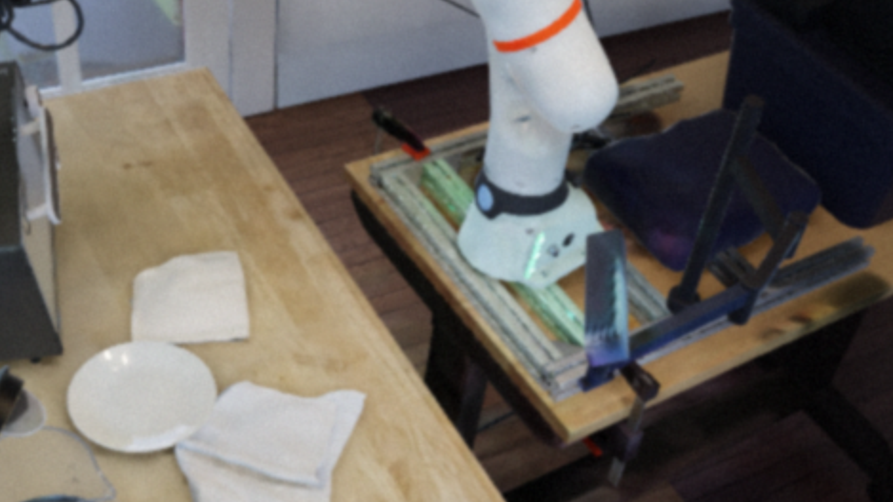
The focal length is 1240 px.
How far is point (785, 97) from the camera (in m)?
2.01
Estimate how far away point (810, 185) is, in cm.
193.4
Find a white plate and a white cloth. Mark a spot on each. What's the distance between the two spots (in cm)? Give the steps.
White plate: at (122, 413), depth ≈ 147.2 cm
White cloth: at (256, 436), depth ≈ 146.0 cm
Offset across the image ≈ 16.2 cm
Depth offset = 147.2 - 146.0 = 1.2 cm
Distance = sqrt(offset across the image^2 + depth offset^2) = sqrt(16.2^2 + 1.2^2) = 16.2 cm
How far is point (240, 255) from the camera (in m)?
1.69
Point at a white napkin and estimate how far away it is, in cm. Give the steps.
Position in the image: (204, 310)
Opposite edges: (129, 300), (245, 295)
Size in pixels = sqrt((245 - 129)^2 + (300 - 295)^2) = 116 px
True size ≈ 14.6 cm
Distance = focal length * true size / size in pixels = 1240 * 14.6 / 116 = 156.1 cm
